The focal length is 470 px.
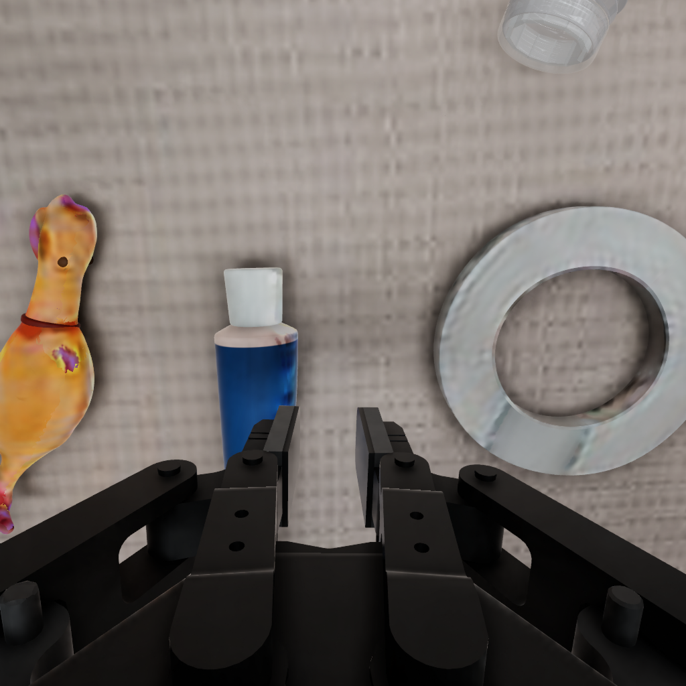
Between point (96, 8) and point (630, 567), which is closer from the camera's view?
point (630, 567)

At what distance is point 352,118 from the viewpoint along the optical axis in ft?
0.665

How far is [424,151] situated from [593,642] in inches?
7.37

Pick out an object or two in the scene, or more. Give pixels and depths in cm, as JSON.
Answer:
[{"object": "clear bottle cap", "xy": [542, 33], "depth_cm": 16.2}, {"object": "orange rubber chicken toy", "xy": [49, 410], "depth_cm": 19.4}, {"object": "light grey tape roll", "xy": [467, 304], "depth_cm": 21.0}]

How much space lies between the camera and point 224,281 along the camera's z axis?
0.217 metres

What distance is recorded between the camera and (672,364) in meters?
0.220

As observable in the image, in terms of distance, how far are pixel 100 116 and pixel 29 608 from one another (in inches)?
7.71

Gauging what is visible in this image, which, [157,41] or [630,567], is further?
[157,41]

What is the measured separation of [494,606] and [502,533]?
0.040 m

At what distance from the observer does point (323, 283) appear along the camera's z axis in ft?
0.717

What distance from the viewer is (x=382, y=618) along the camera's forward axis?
69mm

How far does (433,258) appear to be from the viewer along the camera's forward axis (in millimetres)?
217

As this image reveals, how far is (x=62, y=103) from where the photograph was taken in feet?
0.648

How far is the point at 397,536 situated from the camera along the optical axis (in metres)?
0.079

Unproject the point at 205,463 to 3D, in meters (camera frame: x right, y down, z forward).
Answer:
(-0.070, 0.061, 0.237)

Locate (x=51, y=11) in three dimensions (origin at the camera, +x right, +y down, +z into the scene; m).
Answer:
(-0.118, -0.135, 0.190)

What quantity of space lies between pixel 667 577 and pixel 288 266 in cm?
17.6
